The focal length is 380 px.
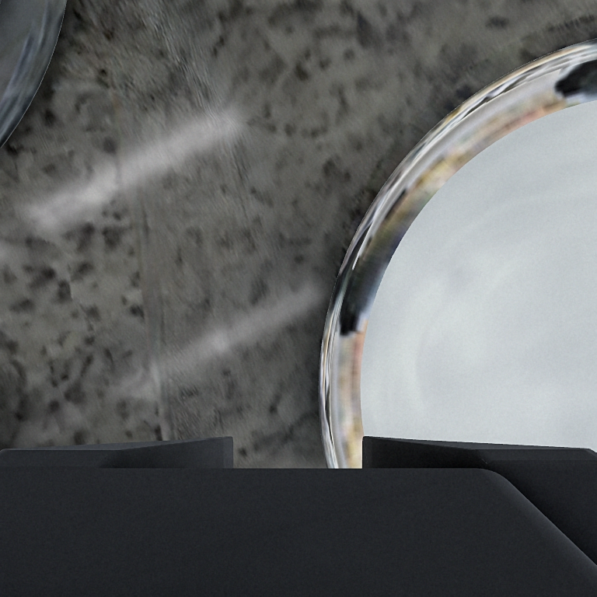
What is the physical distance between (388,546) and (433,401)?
0.177 metres

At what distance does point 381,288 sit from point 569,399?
0.114 metres

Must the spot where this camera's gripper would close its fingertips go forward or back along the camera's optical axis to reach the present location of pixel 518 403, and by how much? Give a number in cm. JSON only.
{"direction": "forward", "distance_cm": 7.6}

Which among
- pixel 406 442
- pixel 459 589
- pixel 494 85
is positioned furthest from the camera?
pixel 494 85

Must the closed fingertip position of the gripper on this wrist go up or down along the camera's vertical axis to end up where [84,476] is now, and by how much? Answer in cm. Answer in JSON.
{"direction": "up", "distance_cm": 3.0}

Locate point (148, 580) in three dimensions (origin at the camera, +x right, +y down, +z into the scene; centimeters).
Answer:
(-1.3, 2.5, 3.4)

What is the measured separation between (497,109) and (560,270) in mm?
88

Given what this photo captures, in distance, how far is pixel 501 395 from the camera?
0.198m

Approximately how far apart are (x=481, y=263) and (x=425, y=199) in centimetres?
4.4

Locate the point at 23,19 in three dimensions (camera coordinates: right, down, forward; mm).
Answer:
(-139, -142, 193)

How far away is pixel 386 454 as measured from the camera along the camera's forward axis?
0.092 m

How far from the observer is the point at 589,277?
0.197 m

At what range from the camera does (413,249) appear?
0.643ft

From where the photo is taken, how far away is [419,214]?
195 mm

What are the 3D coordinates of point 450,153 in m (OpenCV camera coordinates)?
(0.077, -0.074, 0.195)

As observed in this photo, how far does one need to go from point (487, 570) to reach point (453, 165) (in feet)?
0.647

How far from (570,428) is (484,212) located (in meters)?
0.121

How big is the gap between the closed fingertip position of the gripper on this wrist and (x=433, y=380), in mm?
103

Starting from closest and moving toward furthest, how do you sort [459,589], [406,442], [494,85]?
[459,589] < [406,442] < [494,85]

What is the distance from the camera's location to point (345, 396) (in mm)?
198

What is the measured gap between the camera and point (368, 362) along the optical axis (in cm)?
19.7

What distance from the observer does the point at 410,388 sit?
19.8cm

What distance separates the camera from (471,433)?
19.9 cm

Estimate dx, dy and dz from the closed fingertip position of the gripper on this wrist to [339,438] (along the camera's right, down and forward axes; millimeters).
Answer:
(21, 21, 74)

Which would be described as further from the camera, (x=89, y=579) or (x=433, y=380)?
(x=433, y=380)

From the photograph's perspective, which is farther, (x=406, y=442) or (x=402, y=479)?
(x=406, y=442)

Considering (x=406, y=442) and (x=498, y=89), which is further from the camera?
(x=498, y=89)
